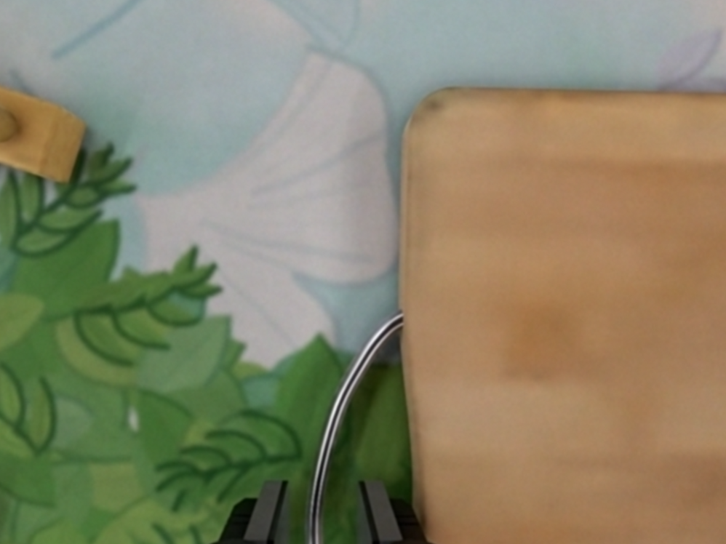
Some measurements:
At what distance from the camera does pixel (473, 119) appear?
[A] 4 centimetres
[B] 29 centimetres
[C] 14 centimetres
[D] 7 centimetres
C

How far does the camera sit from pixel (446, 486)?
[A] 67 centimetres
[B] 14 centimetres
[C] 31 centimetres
B

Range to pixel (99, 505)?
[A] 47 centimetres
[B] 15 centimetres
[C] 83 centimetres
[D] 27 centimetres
B

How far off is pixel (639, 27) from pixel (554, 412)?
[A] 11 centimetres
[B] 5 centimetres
A

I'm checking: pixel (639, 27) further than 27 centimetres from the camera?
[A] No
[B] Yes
A

